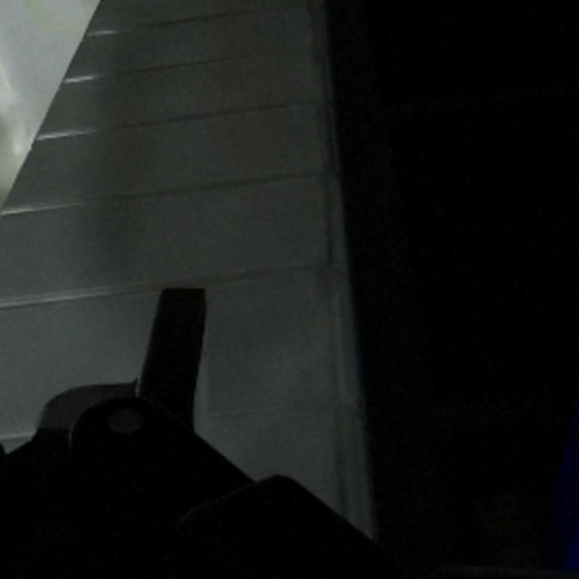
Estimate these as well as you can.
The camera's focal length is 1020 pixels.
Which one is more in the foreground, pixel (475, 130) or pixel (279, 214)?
pixel (279, 214)
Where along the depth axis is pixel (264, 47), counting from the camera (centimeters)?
Depth: 56.8cm.
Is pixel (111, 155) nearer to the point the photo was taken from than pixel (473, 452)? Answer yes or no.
No
